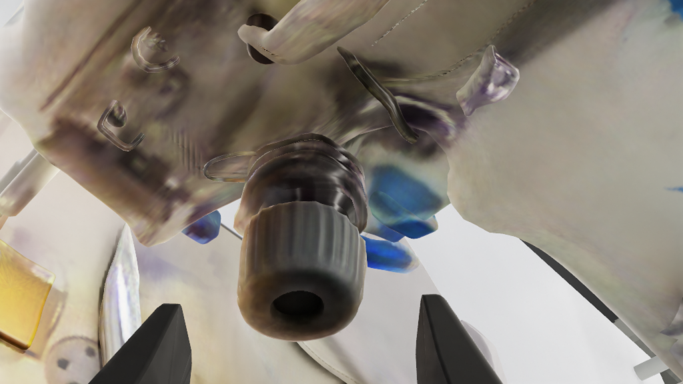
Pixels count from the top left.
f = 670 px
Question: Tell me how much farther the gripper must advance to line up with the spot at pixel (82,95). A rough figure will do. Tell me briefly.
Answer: 2 inches ahead.

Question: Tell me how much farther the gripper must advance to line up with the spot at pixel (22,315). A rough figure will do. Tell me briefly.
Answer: 3 inches ahead.

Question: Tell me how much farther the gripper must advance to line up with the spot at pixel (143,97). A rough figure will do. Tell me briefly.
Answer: 2 inches ahead.

